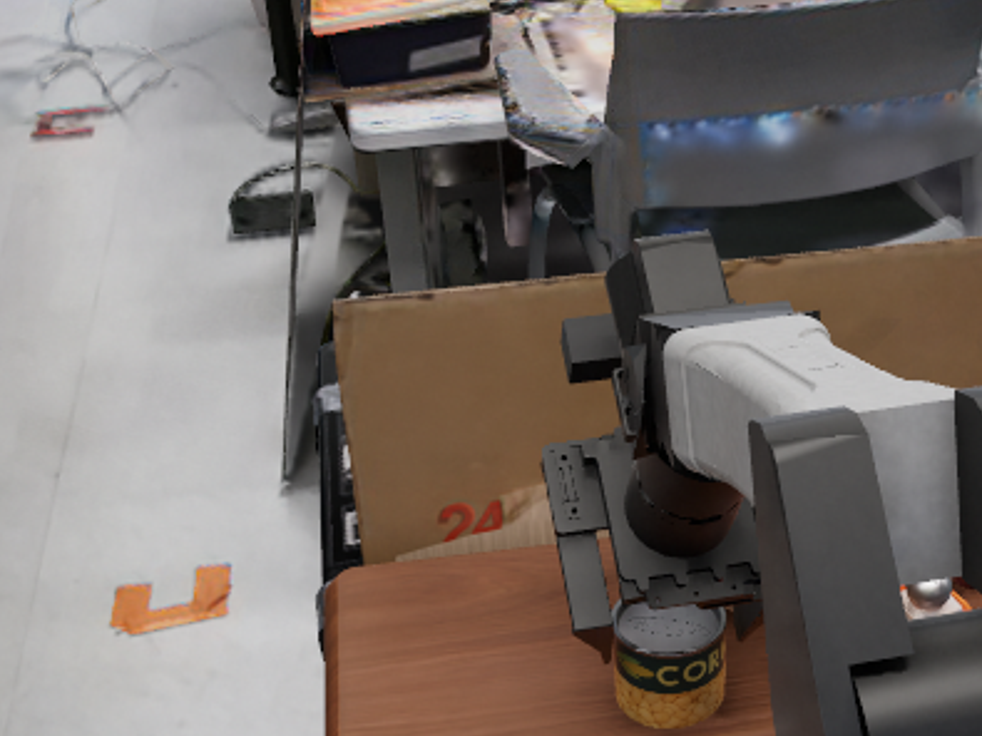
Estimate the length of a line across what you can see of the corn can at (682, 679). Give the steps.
Physical size ≈ 6.0 cm
Endpoints: (617, 684), (723, 677)
Size in pixels = √((723 − 617)² + (684 − 677)²) = 106 px
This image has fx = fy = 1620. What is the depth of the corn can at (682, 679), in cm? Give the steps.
Distance = focal length × physical size / size in pixels = 1620 × 6.0 / 106 = 91.7 cm
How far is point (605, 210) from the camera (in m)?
1.894
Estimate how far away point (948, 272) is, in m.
1.065
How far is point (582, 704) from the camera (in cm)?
94.0
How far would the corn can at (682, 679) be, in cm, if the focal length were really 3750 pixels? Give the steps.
Distance = focal length × physical size / size in pixels = 3750 × 6.0 / 106 = 212.3 cm
